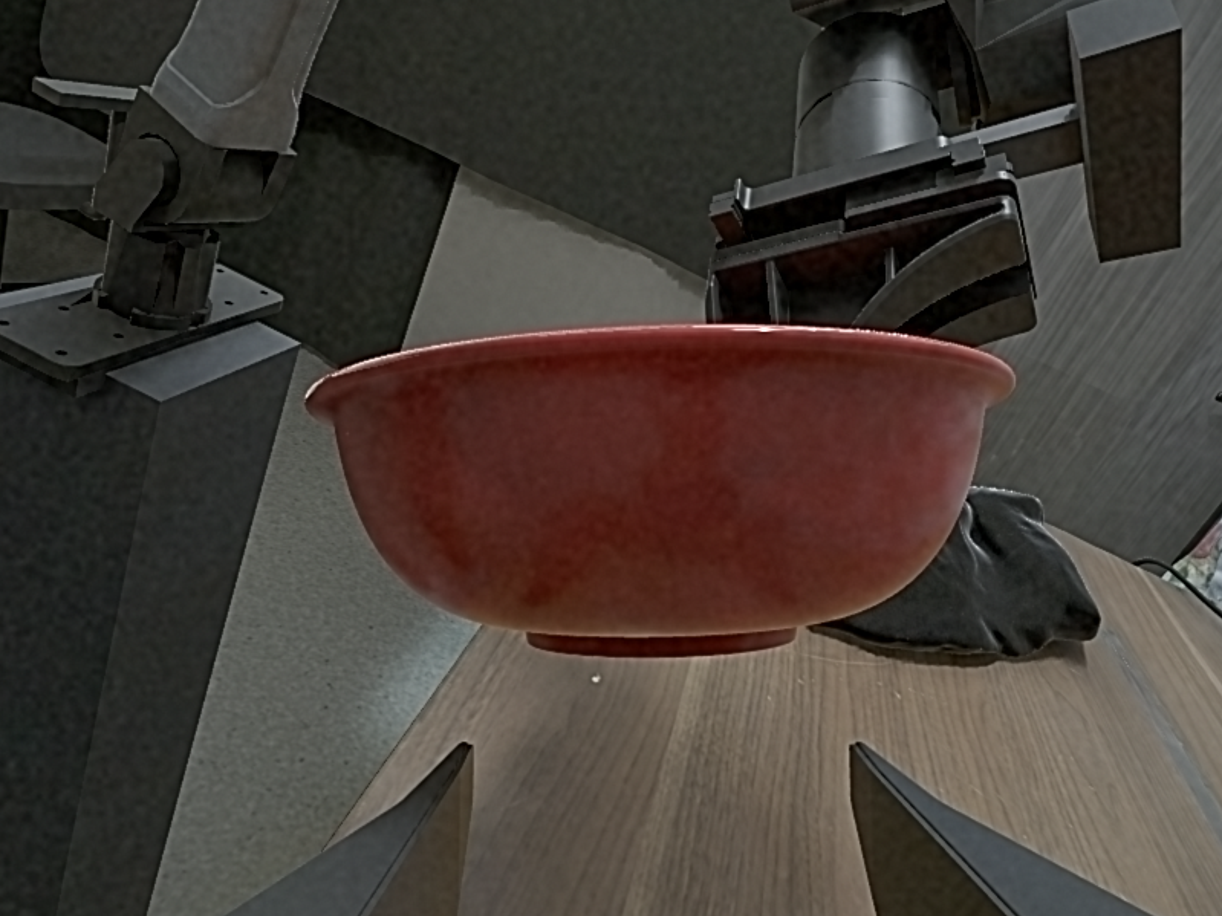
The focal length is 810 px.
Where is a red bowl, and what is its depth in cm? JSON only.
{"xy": [845, 477], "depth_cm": 13.5}
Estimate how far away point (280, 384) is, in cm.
61.0
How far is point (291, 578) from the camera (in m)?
1.60
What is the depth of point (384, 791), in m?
0.32
